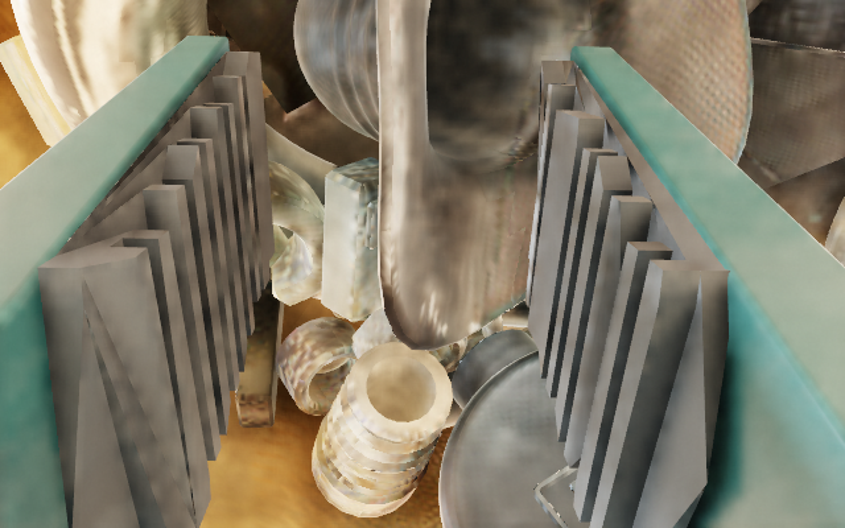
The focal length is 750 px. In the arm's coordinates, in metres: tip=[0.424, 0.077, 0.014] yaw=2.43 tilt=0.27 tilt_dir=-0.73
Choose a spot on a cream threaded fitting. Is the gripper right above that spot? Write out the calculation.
Cream threaded fitting: at (371, 449)
Where the gripper would land: (502, 17)
Offset right in the image ≈ -0.009 m
Offset up in the image ≈ -0.060 m
Image right, in the arm's axes = (cos(yaw), sin(yaw)) = (cos(2.43), sin(2.43)) = (-0.757, 0.653)
Image up, in the arm's axes = (-sin(yaw), cos(yaw)) = (-0.653, -0.757)
Move = offset right × image right + offset up × image up = -0.009 × (-0.757, 0.653) + (-0.060) × (-0.653, -0.757) = (0.046, 0.040) m
Goal = tip + move = (0.424, 0.077) + (0.046, 0.040) = (0.470, 0.117) m
Distance to move = √(0.046² + 0.040²) = 0.061 m
Lined up (within 0.02 m)? 0.061 ≥ 0.02, so no
